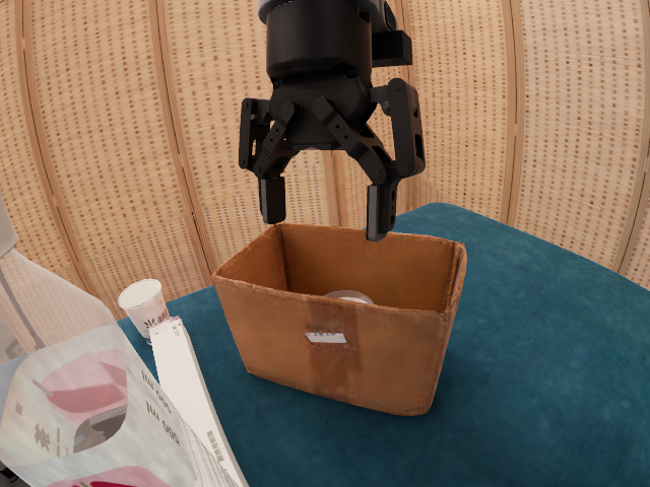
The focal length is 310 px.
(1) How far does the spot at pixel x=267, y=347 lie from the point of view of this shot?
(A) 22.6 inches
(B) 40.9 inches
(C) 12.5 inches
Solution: (C) 12.5 inches
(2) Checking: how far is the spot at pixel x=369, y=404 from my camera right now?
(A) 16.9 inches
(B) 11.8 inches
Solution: (B) 11.8 inches
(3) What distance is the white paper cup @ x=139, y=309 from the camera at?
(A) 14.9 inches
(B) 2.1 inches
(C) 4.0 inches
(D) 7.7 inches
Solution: (A) 14.9 inches
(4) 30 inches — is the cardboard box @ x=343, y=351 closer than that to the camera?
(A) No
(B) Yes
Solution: (B) Yes
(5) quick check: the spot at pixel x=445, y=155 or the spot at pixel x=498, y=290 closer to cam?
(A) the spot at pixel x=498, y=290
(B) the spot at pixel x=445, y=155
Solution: (A) the spot at pixel x=498, y=290
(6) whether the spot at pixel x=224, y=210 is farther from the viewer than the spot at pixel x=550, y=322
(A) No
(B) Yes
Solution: (B) Yes
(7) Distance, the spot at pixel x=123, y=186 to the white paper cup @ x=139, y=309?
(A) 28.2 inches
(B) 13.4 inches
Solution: (A) 28.2 inches
